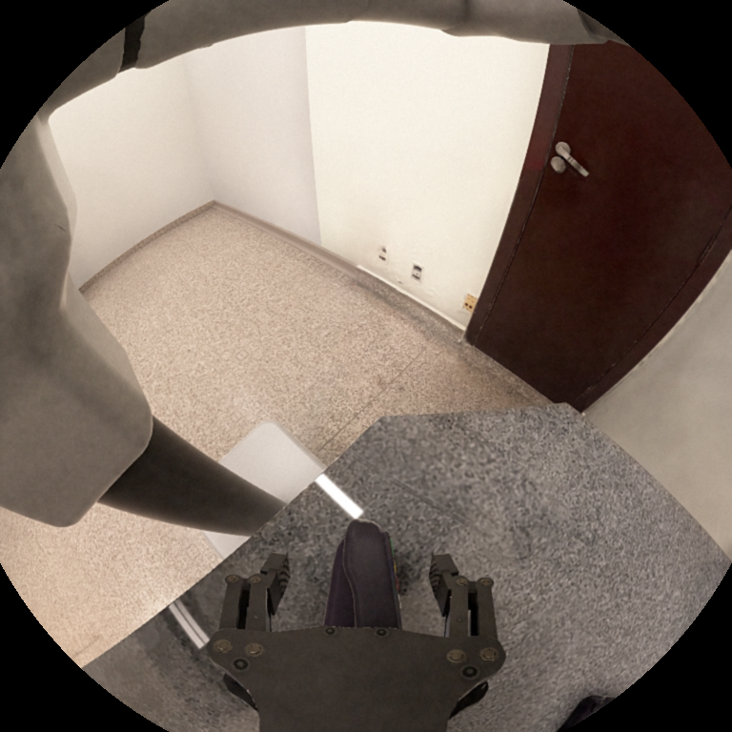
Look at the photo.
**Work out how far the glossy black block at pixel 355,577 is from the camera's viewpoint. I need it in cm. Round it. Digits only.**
11

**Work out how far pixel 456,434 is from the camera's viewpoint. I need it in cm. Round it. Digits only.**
22

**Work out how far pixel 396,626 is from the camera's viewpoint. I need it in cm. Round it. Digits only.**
9

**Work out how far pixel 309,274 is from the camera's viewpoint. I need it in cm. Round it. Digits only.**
180

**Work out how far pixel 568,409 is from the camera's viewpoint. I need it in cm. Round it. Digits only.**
23

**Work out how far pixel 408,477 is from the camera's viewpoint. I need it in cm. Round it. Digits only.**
20

